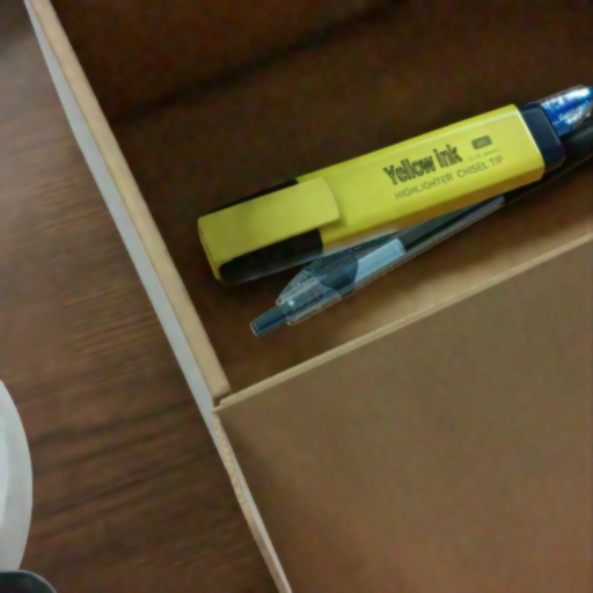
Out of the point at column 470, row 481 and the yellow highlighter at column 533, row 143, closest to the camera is the point at column 470, row 481.
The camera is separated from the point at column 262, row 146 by 40.2 centimeters.
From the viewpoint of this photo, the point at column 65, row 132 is 40.6 centimeters away.
